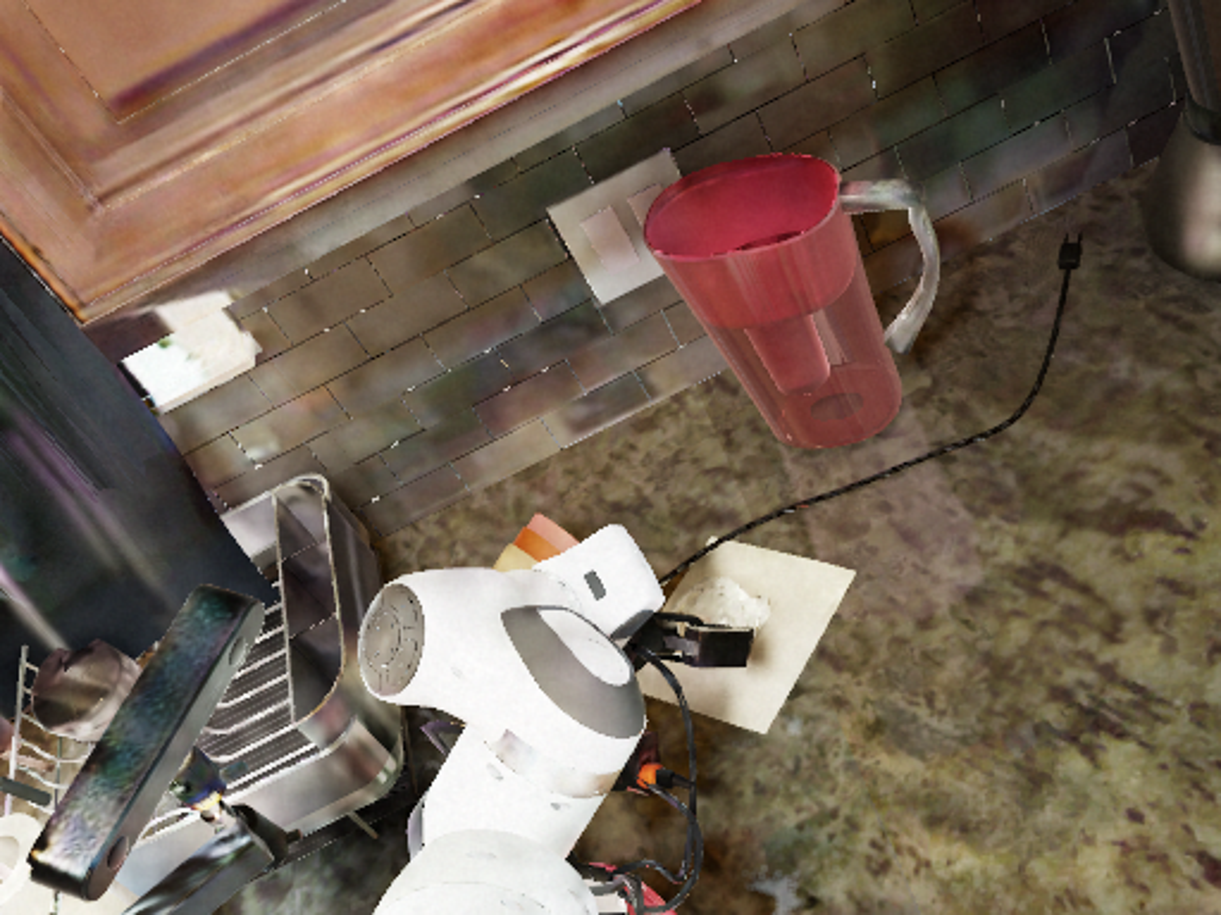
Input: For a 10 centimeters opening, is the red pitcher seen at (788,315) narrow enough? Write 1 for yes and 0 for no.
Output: 0
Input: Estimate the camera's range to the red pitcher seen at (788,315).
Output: 113.5 centimeters.
